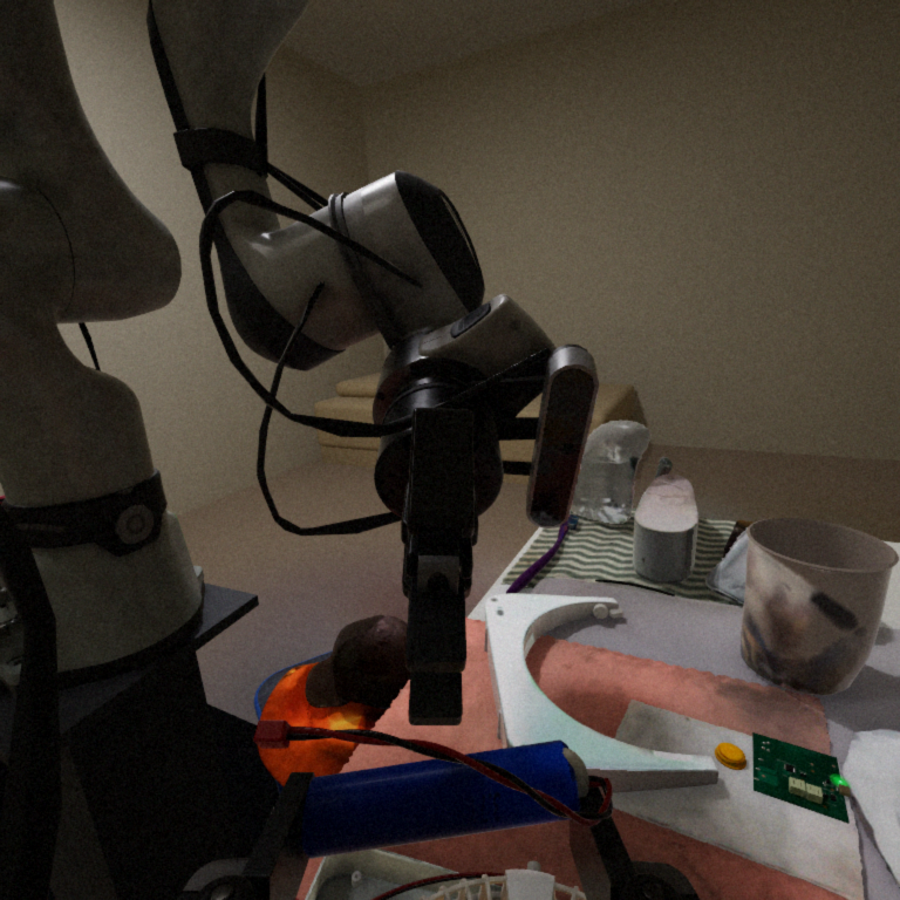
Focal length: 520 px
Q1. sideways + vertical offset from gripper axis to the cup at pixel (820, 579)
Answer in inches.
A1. right by 10.3; up by 0.5

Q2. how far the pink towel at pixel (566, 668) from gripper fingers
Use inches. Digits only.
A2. 11.9

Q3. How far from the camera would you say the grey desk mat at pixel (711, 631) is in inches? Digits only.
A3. 18.6

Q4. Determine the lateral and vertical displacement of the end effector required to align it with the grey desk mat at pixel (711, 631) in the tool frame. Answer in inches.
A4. right by 9.6; down by 2.5

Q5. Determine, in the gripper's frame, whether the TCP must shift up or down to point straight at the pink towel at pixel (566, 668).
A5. down

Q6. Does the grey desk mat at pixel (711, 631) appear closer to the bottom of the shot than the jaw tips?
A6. no

